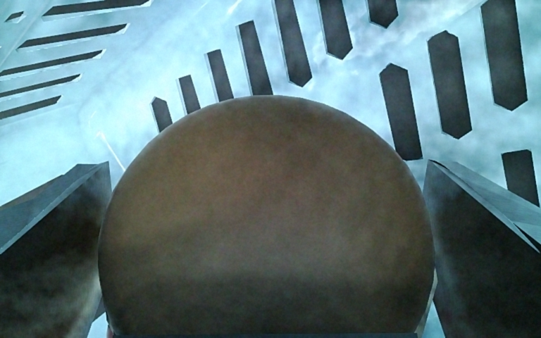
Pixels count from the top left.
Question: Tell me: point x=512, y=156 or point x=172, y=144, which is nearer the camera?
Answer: Point x=172, y=144.

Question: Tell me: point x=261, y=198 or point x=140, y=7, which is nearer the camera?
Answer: Point x=261, y=198.

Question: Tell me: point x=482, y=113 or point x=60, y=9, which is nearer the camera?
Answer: Point x=482, y=113.

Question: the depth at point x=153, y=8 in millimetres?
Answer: Around 210 millimetres.

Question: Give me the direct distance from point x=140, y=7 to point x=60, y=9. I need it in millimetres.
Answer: Around 72 millimetres.

